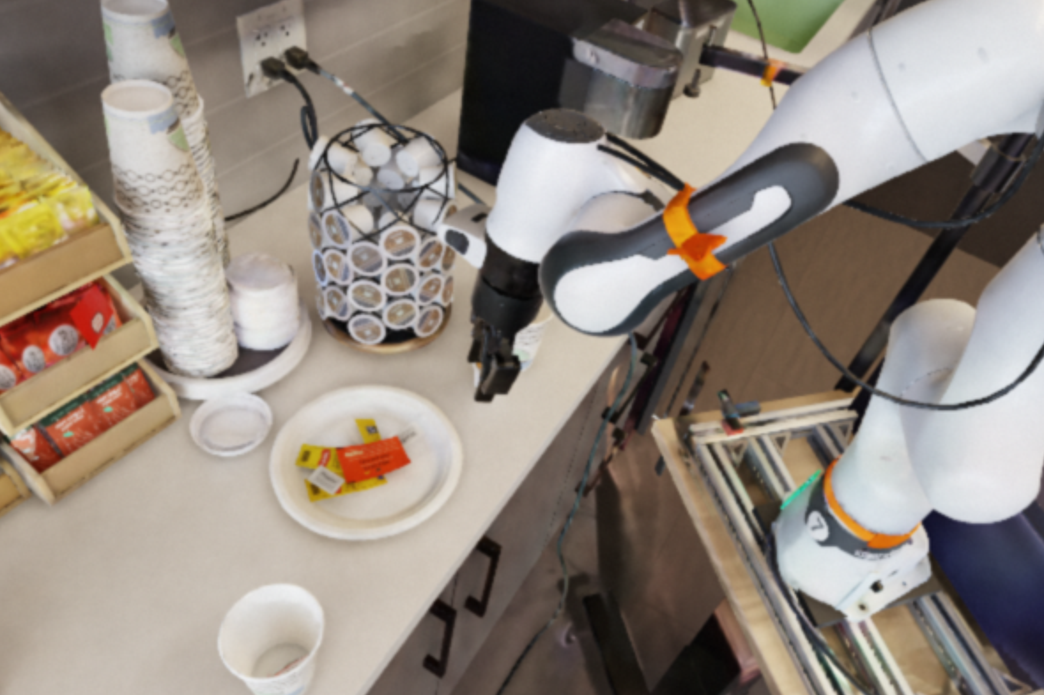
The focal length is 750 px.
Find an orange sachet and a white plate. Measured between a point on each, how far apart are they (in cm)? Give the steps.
Orange sachet: at (370, 457), depth ≈ 92.9 cm
White plate: at (409, 503), depth ≈ 90.6 cm
Gap across the image ≈ 7.5 cm
Depth gap = 92.9 - 90.6 = 2.3 cm
Total distance = √(gap across the image² + depth gap²) = √(7.5² + 2.3²) = 7.8 cm
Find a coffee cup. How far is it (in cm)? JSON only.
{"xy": [255, 635], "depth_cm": 73.0}
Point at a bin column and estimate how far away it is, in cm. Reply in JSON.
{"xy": [30, 274], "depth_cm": 66.6}
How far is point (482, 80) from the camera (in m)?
1.252
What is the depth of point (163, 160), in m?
0.732
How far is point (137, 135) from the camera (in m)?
0.706
